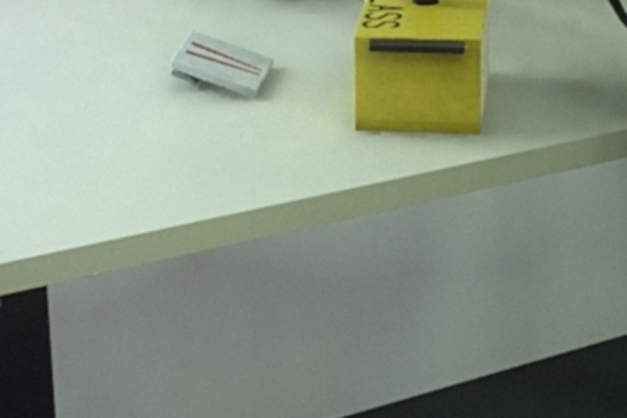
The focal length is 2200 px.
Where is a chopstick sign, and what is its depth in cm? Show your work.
Location: (240, 78)
Edges: (177, 52), (261, 82)
Size in the image = √((261 - 177)² + (82 - 52)²) = 89 px
Real size ≈ 4.9 cm
Depth = focal length · real size / size in the image = 2200 · 4.9 / 89 = 121.1 cm
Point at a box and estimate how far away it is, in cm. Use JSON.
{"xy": [395, 50], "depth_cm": 111.7}
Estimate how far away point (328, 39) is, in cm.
127.9
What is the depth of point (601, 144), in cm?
112.2
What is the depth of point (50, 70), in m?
1.254
